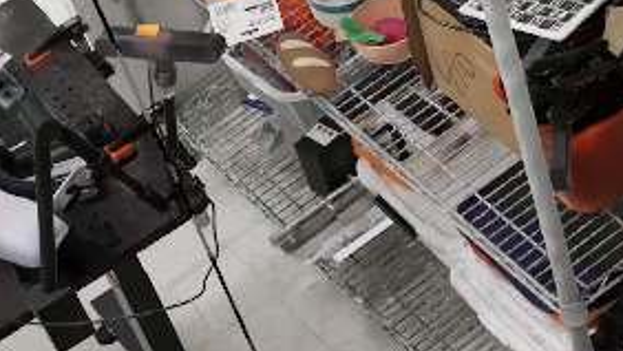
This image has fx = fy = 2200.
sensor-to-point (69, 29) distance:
334 centimeters
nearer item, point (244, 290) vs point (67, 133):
Point (67, 133)
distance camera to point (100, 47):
288 centimeters
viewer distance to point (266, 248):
405 centimeters
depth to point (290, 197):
393 centimeters
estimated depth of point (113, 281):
350 centimeters
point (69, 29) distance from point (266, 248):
85 centimeters
